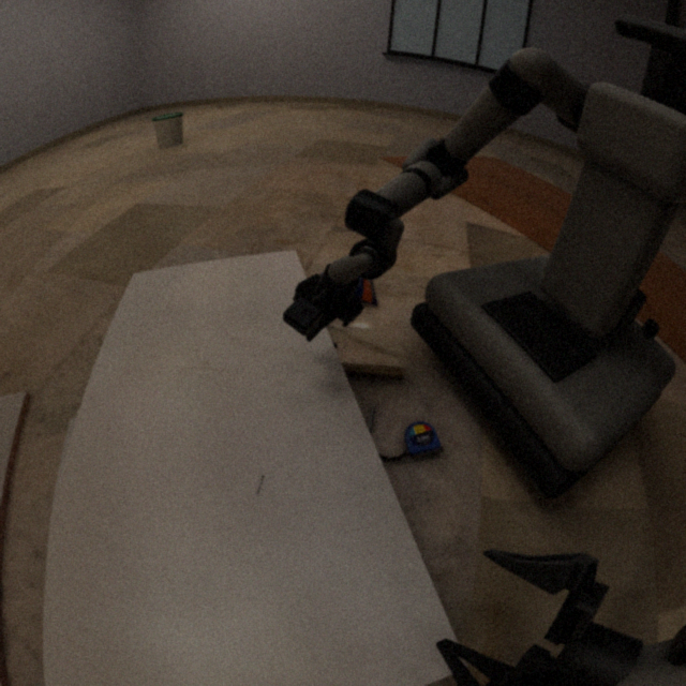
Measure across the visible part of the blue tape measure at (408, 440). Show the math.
True span ≈ 5.3 cm
Edge pixels: (406, 429), (412, 458)
Span in pixels = sqrt((412 - 406)^2 + (458 - 429)^2) = 30 px
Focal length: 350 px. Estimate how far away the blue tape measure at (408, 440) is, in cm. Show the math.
Distance from the camera = focal length * true span / span in pixels = 350 * 5.3 / 30 = 61.8 cm
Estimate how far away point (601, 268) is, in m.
0.464
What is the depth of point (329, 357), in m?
0.665
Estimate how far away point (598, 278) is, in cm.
47.5
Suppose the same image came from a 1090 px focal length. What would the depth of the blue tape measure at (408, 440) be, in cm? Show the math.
Distance from the camera = focal length * true span / span in pixels = 1090 * 5.3 / 30 = 192.6 cm
